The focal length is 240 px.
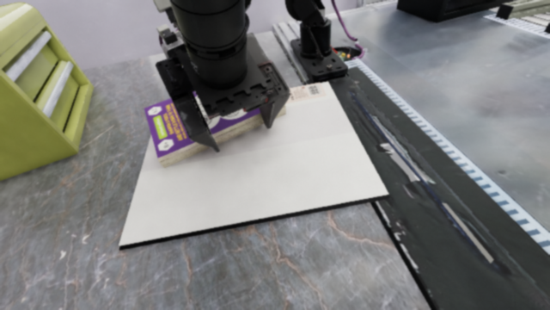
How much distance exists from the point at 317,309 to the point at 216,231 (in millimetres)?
126

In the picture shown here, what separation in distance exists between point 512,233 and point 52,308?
0.439 metres

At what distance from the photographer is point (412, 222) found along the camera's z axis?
242 mm

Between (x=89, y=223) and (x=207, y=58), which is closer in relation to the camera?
(x=207, y=58)

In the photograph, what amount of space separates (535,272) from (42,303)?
0.447m

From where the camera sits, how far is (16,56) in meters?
0.371

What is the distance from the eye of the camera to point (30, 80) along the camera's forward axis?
393 millimetres

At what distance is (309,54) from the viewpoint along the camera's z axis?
19.24 inches

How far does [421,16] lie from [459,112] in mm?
416

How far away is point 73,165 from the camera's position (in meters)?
0.381

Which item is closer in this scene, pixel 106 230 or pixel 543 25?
pixel 106 230

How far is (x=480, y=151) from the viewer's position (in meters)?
0.291

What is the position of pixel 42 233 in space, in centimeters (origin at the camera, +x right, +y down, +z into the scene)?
(-28.7, 9.7, 29.5)

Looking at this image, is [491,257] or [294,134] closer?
[491,257]

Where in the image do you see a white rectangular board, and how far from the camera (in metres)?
(238, 181), 0.302 metres

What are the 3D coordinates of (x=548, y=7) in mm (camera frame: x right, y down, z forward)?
(621, -334, 542)

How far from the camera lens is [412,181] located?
277 millimetres

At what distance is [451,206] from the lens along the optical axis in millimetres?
249
